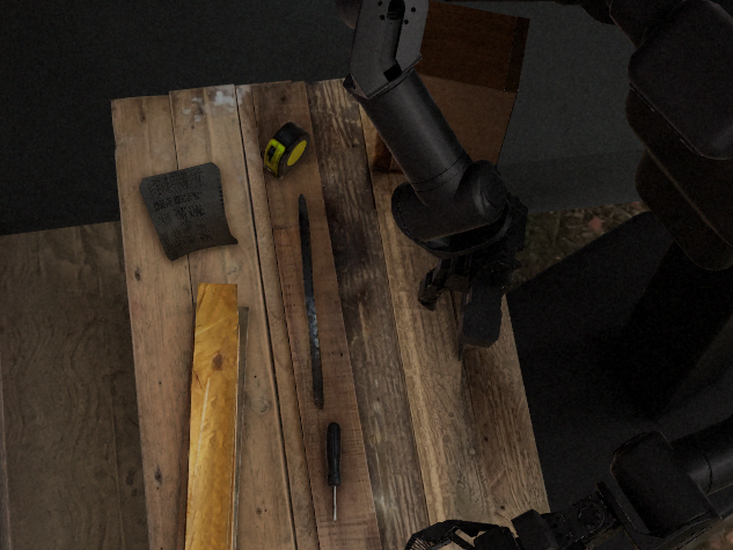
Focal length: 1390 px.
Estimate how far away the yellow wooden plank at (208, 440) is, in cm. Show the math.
Physical size ≈ 5.6 cm
Edges: (190, 440), (232, 442)
Size in pixels = √((232 - 190)² + (442 - 440)²) = 42 px
Distance from the camera = focal length × physical size / size in pixels = 1390 × 5.6 / 42 = 185.3 cm
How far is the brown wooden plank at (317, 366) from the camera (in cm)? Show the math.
Physical size ≈ 8.1 cm
Edges: (293, 370), (350, 361)
Size in pixels = √((350 - 293)² + (370 - 361)²) = 58 px
Distance from the camera = focal length × physical size / size in pixels = 1390 × 8.1 / 58 = 194.1 cm
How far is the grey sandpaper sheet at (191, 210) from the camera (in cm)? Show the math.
Physical size ≈ 10.9 cm
Edges: (152, 221), (223, 202)
Size in pixels = √((223 - 152)² + (221 - 202)²) = 73 px
Distance from the camera = focal length × physical size / size in pixels = 1390 × 10.9 / 73 = 207.5 cm
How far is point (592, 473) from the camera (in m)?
2.539
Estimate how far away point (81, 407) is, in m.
2.754
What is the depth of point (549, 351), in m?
2.633
